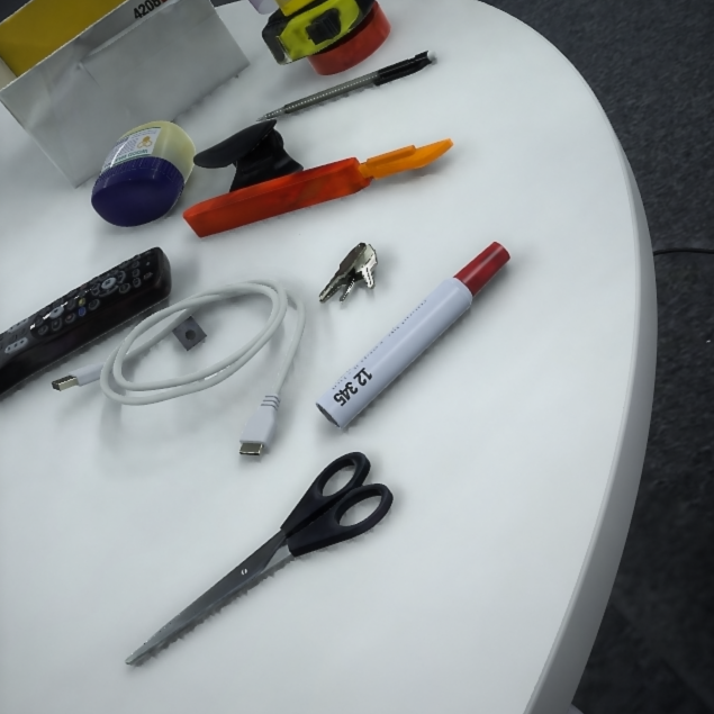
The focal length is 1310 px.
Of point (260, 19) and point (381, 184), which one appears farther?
point (260, 19)

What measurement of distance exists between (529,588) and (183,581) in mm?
191

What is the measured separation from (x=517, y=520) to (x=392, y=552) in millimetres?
60

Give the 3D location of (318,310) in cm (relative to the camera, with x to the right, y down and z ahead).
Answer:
(-2.2, -2.6, 73.9)

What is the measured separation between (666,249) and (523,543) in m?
1.339

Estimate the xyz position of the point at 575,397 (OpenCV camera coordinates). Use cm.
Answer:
(9.7, 1.8, 58.0)

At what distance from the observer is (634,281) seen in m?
0.614

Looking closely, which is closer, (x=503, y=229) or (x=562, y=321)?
(x=562, y=321)

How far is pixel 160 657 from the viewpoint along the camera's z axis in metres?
0.600

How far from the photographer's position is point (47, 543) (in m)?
0.714

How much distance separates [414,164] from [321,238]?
0.073 meters

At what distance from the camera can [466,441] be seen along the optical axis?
23.48 inches

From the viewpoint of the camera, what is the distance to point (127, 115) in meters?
1.039

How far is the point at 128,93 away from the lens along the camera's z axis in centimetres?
103.2

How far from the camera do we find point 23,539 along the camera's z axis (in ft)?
2.396

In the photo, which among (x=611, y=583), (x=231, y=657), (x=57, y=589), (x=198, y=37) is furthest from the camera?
(x=198, y=37)

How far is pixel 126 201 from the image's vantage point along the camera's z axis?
0.922m

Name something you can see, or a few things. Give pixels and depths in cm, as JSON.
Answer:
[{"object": "white marker", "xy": [434, 315], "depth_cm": 65.2}, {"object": "black handset", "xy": [23, 339], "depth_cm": 84.9}, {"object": "rounded container", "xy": [142, 171], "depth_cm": 90.6}, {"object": "red-orange bar", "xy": [202, 220], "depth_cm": 86.3}, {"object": "white cable coil", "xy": [265, 419], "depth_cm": 67.4}, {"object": "black scissors", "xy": [316, 532], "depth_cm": 59.6}]
